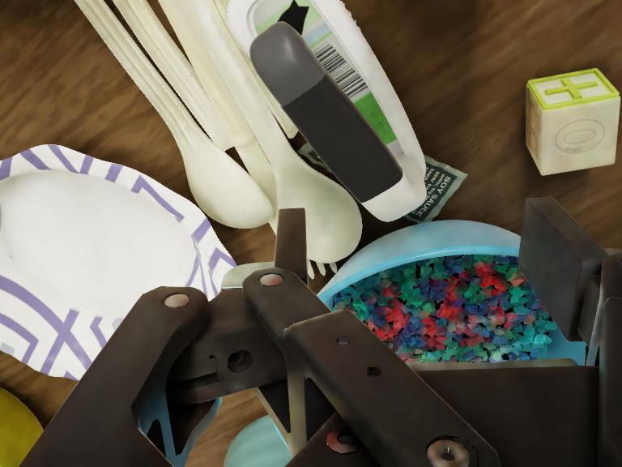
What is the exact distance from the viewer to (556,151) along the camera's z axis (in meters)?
0.24

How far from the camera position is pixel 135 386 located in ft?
0.31

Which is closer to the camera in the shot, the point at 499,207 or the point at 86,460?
the point at 86,460

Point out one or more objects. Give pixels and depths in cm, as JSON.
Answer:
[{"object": "blue bowl", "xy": [502, 241], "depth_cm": 24.1}, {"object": "plastic spoon", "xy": [215, 181], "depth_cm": 27.8}, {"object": "disposable utensil", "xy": [176, 74], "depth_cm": 26.1}, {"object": "scrub brush", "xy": [325, 87], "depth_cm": 19.5}, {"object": "toy block", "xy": [568, 106], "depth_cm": 23.4}]

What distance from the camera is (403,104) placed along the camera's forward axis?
267 mm

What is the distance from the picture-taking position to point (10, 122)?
0.930ft

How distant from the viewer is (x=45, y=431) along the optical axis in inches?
3.42

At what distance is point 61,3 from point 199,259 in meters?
0.13

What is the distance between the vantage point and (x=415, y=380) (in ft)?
0.29

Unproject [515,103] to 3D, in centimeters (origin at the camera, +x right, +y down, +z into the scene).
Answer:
(8.8, -5.6, 26.4)

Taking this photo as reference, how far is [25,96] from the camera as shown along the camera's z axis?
275 millimetres

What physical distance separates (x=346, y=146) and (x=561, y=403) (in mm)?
130

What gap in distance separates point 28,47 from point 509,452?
10.10 inches

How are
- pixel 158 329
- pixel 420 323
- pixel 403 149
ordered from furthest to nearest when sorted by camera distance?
pixel 420 323 → pixel 403 149 → pixel 158 329

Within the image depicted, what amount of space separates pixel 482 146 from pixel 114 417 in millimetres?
225

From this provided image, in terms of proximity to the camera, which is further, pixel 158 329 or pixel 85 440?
pixel 158 329

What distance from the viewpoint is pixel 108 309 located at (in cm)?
34.6

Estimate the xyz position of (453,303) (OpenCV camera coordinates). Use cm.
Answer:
(7.2, 3.5, 30.7)
